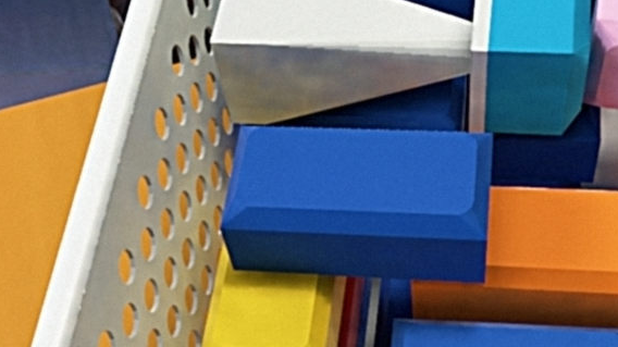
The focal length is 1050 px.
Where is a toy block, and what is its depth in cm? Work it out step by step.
Location: (304, 31)
Edges: (211, 38), (589, 49)
Span in pixels = sqrt((589 - 211)^2 + (49 - 38)^2) = 378 px
Physical span: about 9.7 cm
Depth = focal length * physical span / span in pixels = 1050 * 9.7 / 378 = 26.9 cm
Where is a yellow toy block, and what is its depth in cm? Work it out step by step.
Location: (255, 320)
Edges: (208, 318), (338, 336)
Span in pixels = sqrt((338 - 208)^2 + (336 - 318)^2) = 131 px
Physical span: about 3.6 cm
Depth = focal length * physical span / span in pixels = 1050 * 3.6 / 131 = 28.9 cm
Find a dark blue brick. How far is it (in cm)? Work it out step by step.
Location: (421, 182)
Edges: (226, 195), (489, 208)
Span in pixels = sqrt((489 - 226)^2 + (208 - 195)^2) = 263 px
Physical span: about 6.4 cm
Depth = focal length * physical span / span in pixels = 1050 * 6.4 / 263 = 25.6 cm
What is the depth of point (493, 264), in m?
0.266
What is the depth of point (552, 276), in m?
0.264
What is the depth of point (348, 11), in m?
0.281
